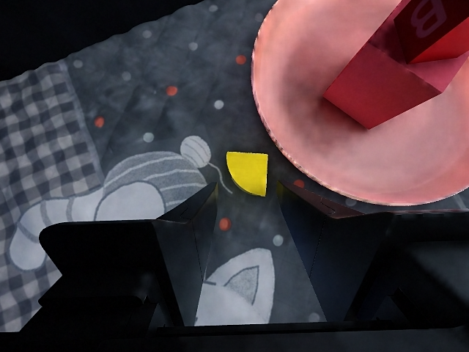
Estimate the sideways and vertical offset of point <190, 154> from the gripper's line of sight. Answer in a sentence.
Answer:
The offset is 4.6 cm left and 1.4 cm up.
In 3D, how far are the fingertips from point <215, 165>? Tell me briefly.
Answer:
Estimated at 4.0 cm.
For a student exercise: find the displacement, in the gripper frame, from the fingertips to the red cube @ <385, 72>. Reply in plain English.
Answer:
To get to the red cube @ <385, 72>: 8.5 cm right, 7.1 cm up and 1.8 cm forward.
What two moves in the plane normal to the approach direction would put the TCP in line with point <4, 206>? Answer in a sentence.
Answer:
Correction is 20.6 cm left and 2.7 cm down.
how far ahead along the gripper direction is point <190, 154>
Tell me briefly.
Answer:
Around 3.5 cm forward.
